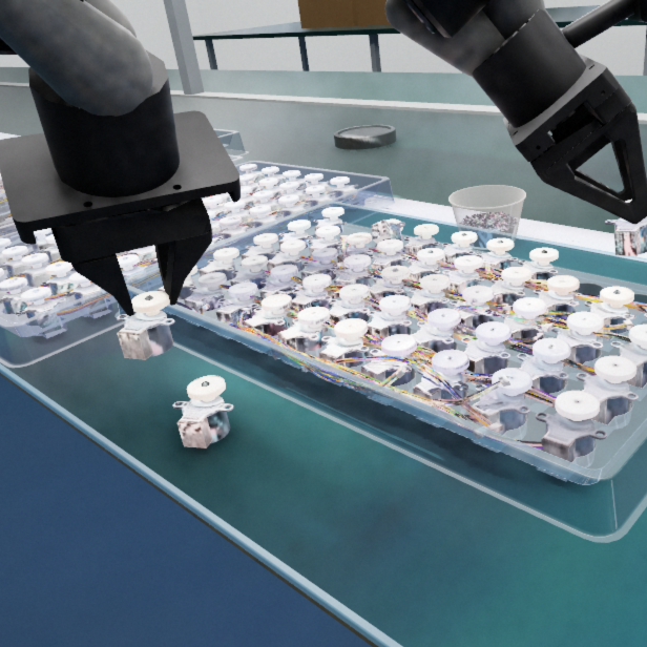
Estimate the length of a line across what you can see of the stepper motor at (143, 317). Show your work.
Actual span ≈ 3.8 cm
Edges: (138, 295), (152, 357)
Span in the image = √((152 - 138)² + (357 - 295)²) = 64 px
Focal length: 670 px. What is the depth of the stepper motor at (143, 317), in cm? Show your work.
Depth = focal length · actual span / span in the image = 670 · 3.8 / 64 = 39.8 cm
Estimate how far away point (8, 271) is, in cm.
63.7
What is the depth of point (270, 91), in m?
1.792
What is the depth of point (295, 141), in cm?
119.9
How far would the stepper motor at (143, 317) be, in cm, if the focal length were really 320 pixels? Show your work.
Depth = focal length · actual span / span in the image = 320 · 3.8 / 64 = 19.0 cm
